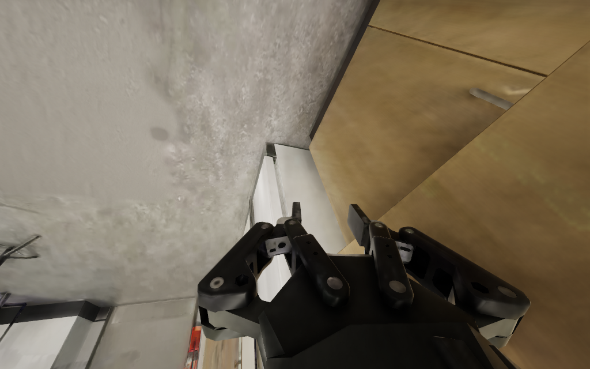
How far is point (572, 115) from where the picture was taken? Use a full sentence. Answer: The distance from the camera to point (572, 115) is 3.7 inches.
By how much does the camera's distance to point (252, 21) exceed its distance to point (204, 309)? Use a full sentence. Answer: The range offset of point (252, 21) beyond point (204, 309) is 18.9 inches.
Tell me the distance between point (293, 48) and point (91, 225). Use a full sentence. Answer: The actual distance between point (293, 48) and point (91, 225) is close to 61.1 inches.
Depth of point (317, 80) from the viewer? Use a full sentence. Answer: In this image, the depth of point (317, 80) is roughly 28.4 inches.
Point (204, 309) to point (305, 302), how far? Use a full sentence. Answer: The Euclidean distance from point (204, 309) to point (305, 302) measures 1.8 inches.
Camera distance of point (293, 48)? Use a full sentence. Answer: From the viewpoint of this photo, point (293, 48) is 24.8 inches away.
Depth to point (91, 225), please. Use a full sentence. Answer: The photo places point (91, 225) at a depth of 43.7 inches.
